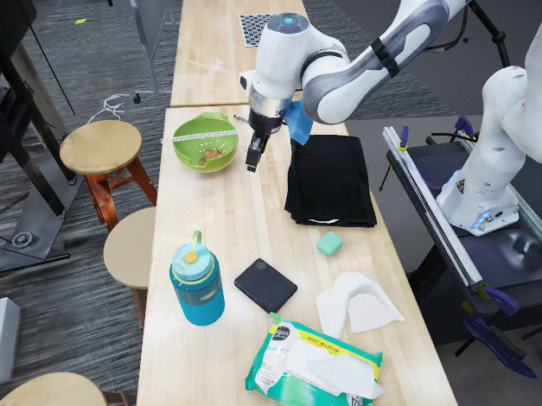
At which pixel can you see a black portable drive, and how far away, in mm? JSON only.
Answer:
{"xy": [277, 288], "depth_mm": 802}

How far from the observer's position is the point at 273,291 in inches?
31.30

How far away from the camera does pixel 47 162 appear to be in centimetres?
218.2

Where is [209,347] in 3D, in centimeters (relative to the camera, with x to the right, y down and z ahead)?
(-12.6, 29.7, 73.0)

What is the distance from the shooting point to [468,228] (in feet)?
3.18

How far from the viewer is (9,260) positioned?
1.75 m

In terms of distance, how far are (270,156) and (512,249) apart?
0.71 meters

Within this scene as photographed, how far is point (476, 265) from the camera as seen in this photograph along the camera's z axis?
0.92m

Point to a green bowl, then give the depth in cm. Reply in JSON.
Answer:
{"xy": [188, 151], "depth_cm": 107.0}

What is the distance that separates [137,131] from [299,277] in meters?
1.14

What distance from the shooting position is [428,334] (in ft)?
2.50

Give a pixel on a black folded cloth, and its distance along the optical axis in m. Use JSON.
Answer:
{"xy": [319, 184], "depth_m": 0.994}

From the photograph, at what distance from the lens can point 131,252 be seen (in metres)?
1.24

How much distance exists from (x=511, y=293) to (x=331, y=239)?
0.47 meters

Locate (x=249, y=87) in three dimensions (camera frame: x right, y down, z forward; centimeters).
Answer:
(-4.3, -23.0, 71.2)

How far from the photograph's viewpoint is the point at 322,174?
3.354 ft

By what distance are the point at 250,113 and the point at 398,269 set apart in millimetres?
507

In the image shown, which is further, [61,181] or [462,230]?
[61,181]

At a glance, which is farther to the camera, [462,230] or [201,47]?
[201,47]

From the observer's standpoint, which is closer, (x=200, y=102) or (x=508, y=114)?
(x=508, y=114)

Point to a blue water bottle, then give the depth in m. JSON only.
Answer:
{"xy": [207, 292], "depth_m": 0.642}
